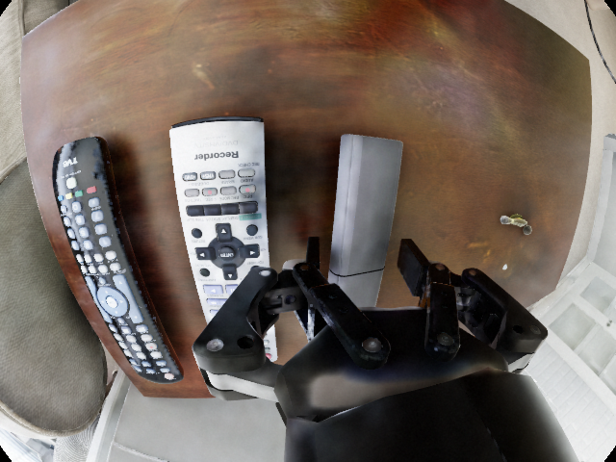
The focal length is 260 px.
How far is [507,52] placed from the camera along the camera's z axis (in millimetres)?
143

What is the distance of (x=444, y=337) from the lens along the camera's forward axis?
0.237 feet

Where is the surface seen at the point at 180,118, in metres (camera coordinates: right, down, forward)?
(-0.077, -0.068, 0.134)

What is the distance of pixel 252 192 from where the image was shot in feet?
0.439

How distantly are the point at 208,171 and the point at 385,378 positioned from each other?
0.395 ft

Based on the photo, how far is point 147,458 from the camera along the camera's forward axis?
168mm

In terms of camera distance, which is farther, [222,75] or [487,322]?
[222,75]

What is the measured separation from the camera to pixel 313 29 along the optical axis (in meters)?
0.125

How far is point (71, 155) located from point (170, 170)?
0.068m

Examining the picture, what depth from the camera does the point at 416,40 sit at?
0.135 m

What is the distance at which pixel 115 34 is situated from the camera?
9.9cm

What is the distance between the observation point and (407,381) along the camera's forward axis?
6.4 cm

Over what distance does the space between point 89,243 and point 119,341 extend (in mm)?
88

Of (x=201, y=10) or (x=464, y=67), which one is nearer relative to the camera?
(x=201, y=10)

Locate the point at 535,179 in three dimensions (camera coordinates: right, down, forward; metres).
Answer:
(0.246, -0.056, 0.199)

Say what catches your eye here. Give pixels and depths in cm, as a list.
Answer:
- grey bar (355,216): 14.5 cm
- black remote (97,268): 12.8 cm
- silver remote (218,212): 13.5 cm

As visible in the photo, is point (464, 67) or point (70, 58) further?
point (464, 67)

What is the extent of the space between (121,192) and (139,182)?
0.63 inches
